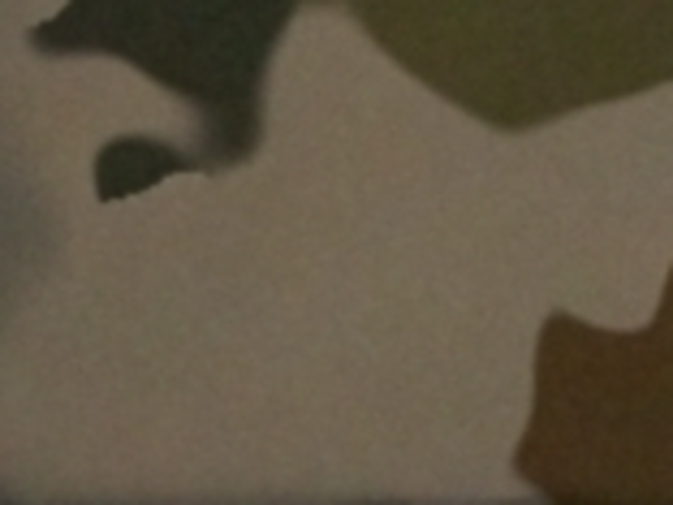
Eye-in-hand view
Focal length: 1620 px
Input: distance from point (x=265, y=369) to point (x=84, y=79)? (Unit: m)
Output: Close to 0.022 metres.
Input: Guess how far point (x=394, y=200) is from the lens. (Unit: m)
Output: It's about 0.106 metres away.
Input: I'm wondering how far point (x=601, y=416) is from point (x=239, y=118). (Unit: m)
Output: Approximately 0.031 metres.
Input: Can you estimate how far point (x=459, y=97) is from point (x=273, y=179)? (Unit: m)
Output: The distance is about 0.013 metres.
Input: How far into the scene is point (x=273, y=179), counting from the camera? (Unit: m)
Output: Roughly 0.106 metres from the viewpoint.
